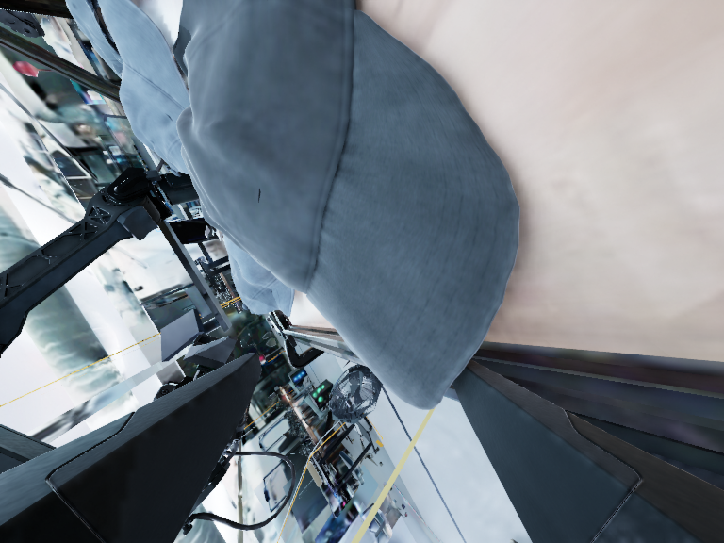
- The spot at pixel (337, 278) — depth? (Unit: inches)
- ~3.4 inches
- The spot at pixel (246, 141) — depth? (Unit: inches)
- ~2.9 inches
- The spot at pixel (477, 123) — depth? (Unit: inches)
- ~2.6 inches
